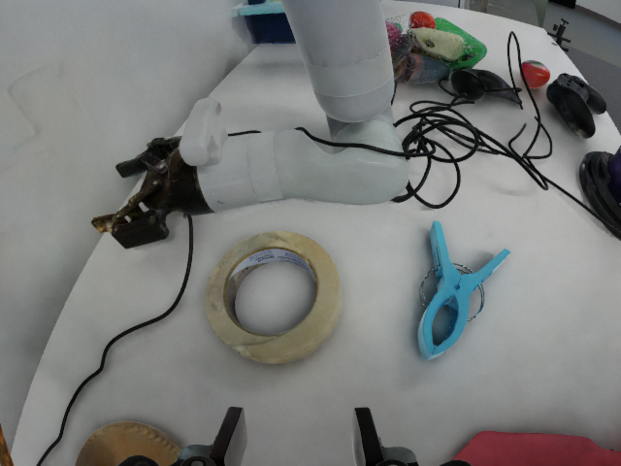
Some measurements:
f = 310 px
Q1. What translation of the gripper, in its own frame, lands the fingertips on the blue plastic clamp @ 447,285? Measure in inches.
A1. 4.6 in right, then 1.6 in up, then 4.3 in forward

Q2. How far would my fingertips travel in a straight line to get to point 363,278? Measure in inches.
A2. 6.4 in

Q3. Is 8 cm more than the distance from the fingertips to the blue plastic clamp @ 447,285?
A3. no

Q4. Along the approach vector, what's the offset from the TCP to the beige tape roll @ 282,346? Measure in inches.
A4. 3.9 in

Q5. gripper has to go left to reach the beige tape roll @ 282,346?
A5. yes

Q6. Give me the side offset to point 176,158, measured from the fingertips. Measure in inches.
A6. 5.2 in left

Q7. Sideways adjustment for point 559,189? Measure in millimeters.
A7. 308 mm right

